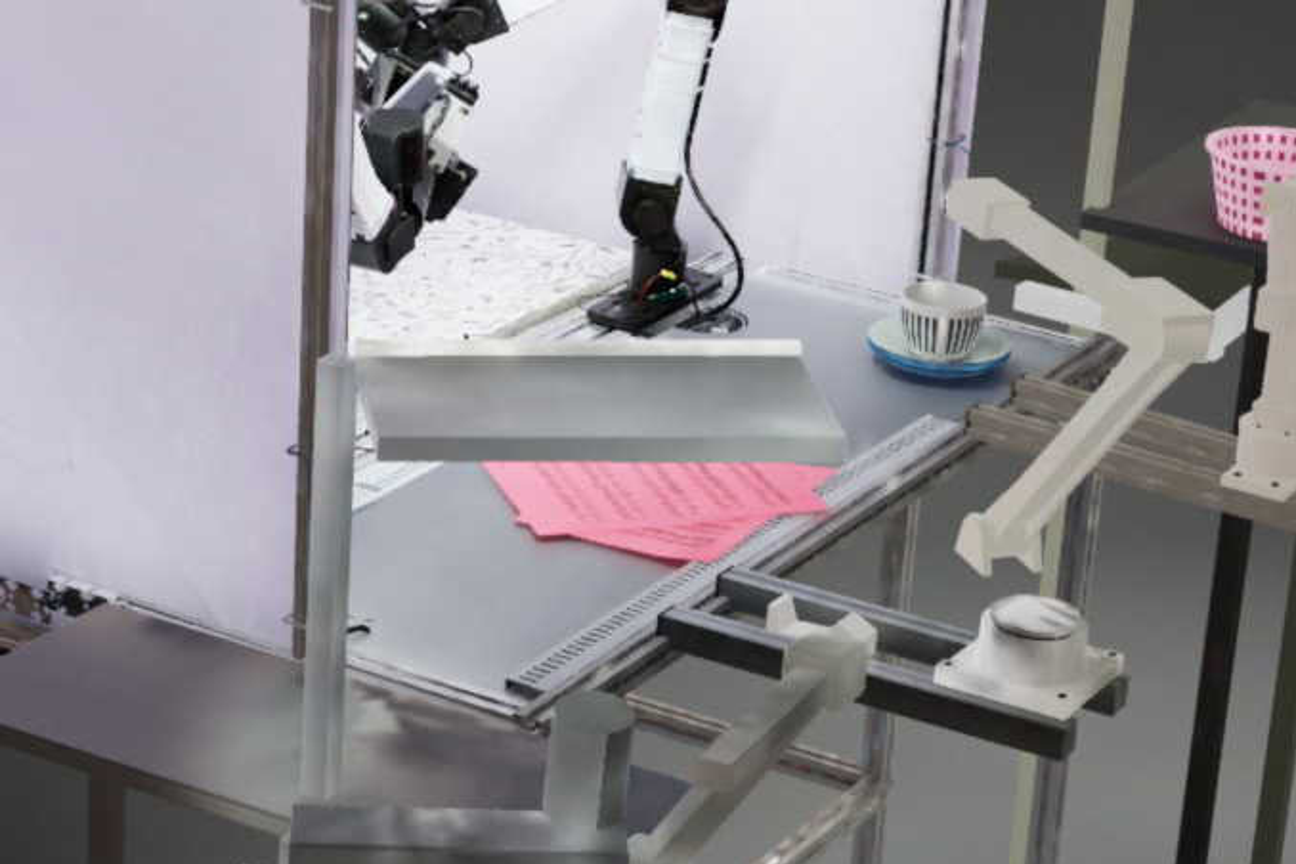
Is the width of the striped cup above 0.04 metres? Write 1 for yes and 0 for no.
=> 1
